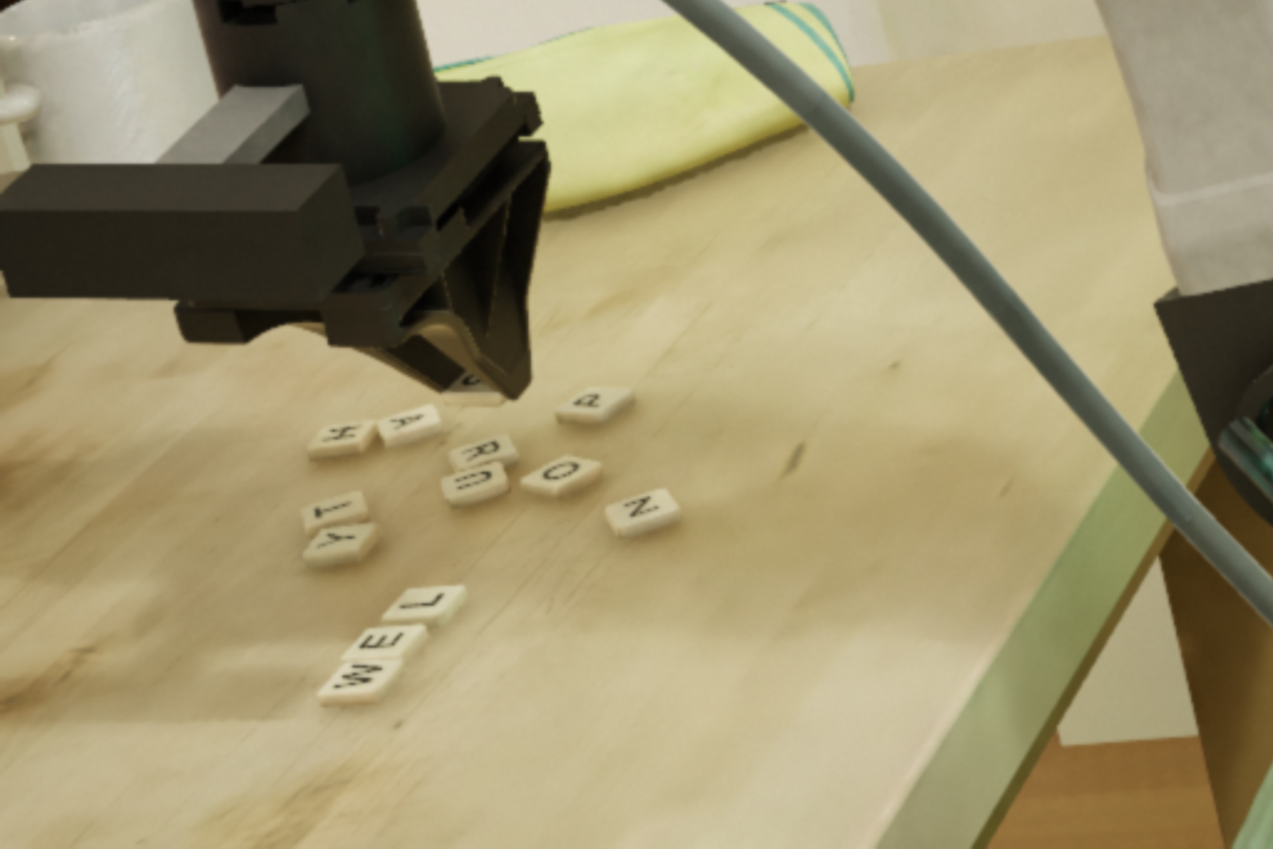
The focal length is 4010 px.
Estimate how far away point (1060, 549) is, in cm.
106.5
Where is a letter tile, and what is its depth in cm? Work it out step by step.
Pixel: (400, 433)
Edges: (380, 435), (438, 417)
Apparent size = √((438 − 380)² + (435 − 417)²) = 61 px
Actual size ≈ 1.9 cm
Distance from the camera = focal length × actual size / apparent size = 4010 × 1.9 / 61 = 124.9 cm
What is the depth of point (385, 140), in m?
1.046
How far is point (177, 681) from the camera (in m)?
1.126
